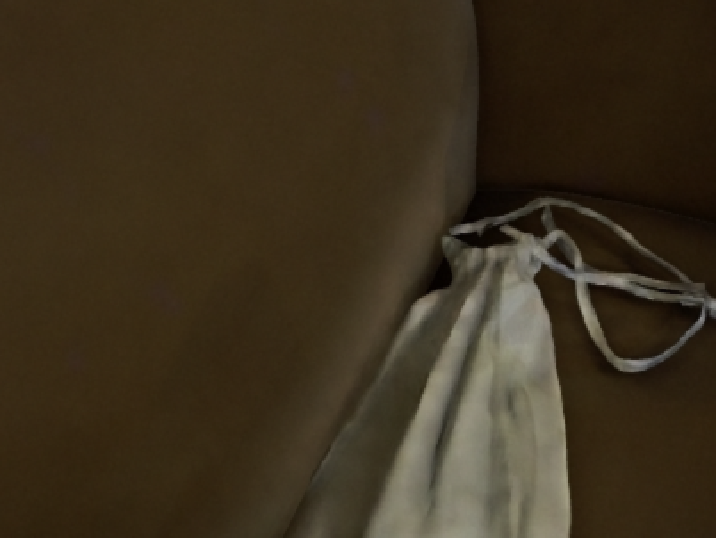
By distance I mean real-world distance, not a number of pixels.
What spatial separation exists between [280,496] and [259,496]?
2.9 centimetres

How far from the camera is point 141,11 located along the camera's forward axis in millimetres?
105

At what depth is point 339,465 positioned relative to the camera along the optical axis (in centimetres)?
24.9

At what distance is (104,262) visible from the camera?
10.6 centimetres

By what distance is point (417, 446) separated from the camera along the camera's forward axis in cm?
21.8

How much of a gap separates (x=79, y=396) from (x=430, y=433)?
0.515 ft

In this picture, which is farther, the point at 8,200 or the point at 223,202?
the point at 223,202

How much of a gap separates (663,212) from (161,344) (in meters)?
0.368

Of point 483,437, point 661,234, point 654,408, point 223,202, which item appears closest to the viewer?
point 223,202

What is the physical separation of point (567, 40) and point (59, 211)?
32.1cm

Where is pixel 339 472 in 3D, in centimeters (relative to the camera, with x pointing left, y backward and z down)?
(0.9, -24.6, 9.8)

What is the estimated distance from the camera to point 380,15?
185 mm

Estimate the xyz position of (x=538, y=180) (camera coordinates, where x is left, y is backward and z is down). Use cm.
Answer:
(-14.6, -41.1, -7.2)

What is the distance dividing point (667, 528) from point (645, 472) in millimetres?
30

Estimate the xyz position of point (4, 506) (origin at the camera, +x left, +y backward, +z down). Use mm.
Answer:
(75, -89, 50)

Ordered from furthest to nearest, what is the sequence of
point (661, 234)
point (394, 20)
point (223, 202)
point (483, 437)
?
point (661, 234) → point (483, 437) → point (394, 20) → point (223, 202)

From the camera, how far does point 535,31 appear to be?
12.47 inches

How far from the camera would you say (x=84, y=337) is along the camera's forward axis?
4.08 inches

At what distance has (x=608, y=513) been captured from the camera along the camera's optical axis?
8.32 inches

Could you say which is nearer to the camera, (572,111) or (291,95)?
(291,95)

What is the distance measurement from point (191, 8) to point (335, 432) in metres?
0.217

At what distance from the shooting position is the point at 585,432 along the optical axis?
0.798 feet

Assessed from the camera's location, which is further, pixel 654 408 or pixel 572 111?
pixel 572 111
